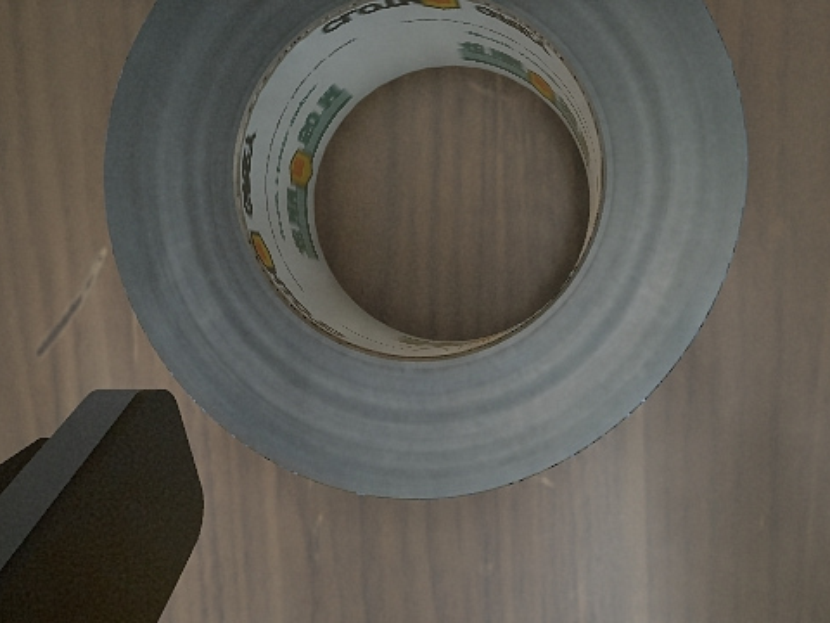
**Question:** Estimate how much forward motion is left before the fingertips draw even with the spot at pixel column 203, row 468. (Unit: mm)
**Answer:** 87 millimetres more.

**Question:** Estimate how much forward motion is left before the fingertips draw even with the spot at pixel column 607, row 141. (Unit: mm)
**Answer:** 77 millimetres more.

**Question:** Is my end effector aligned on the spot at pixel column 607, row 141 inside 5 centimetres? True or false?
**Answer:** True.

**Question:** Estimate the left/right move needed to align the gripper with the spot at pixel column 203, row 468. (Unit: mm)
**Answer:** My estimate is 95 millimetres to the left.

